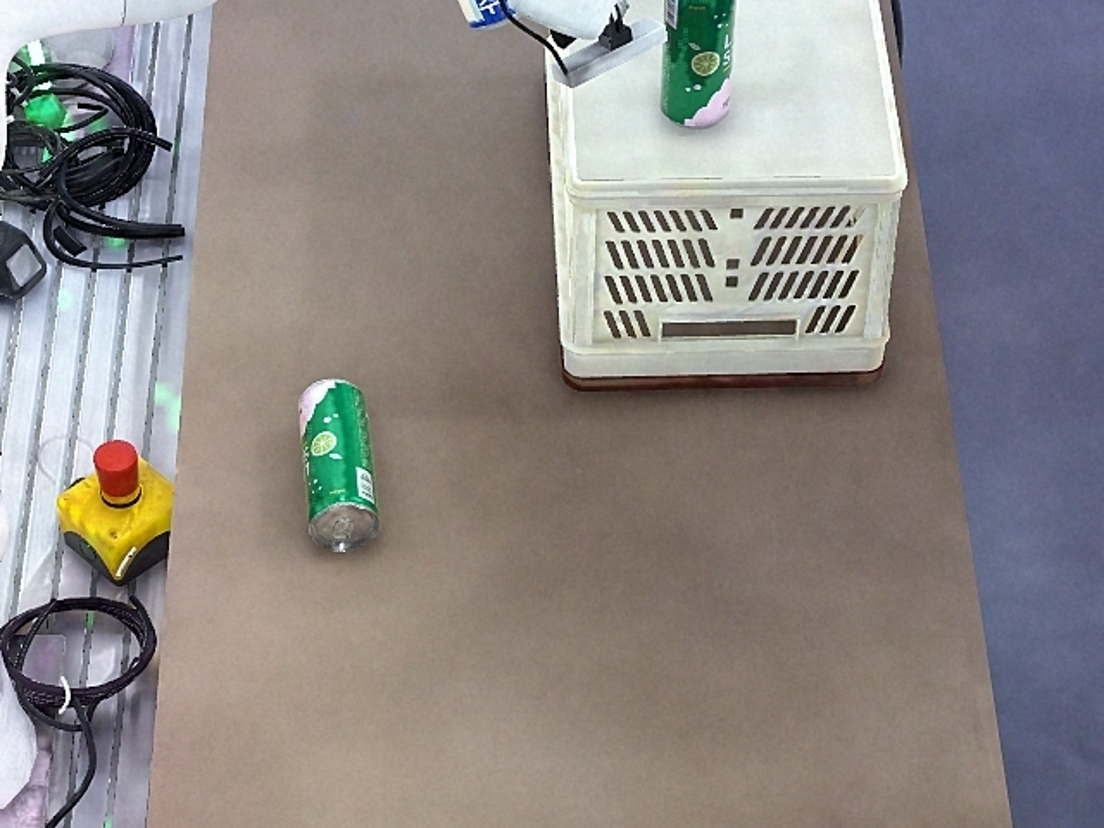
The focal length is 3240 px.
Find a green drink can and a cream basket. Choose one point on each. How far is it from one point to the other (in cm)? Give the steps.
Green drink can: pixel (342, 476), depth ≈ 237.6 cm
Cream basket: pixel (827, 81), depth ≈ 244.7 cm
Difference in the image plane ≈ 46.8 cm
Depth difference = 244.7 − 237.6 = 7.1 cm
Straight-line distance = √(difference in the image plane² + depth difference²) = √(46.8² + 7.1²) = 47.3 cm
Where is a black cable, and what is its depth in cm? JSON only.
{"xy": [88, 214], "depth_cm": 278.0}
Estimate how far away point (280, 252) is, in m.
2.617
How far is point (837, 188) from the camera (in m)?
2.373
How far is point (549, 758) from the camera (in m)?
2.266
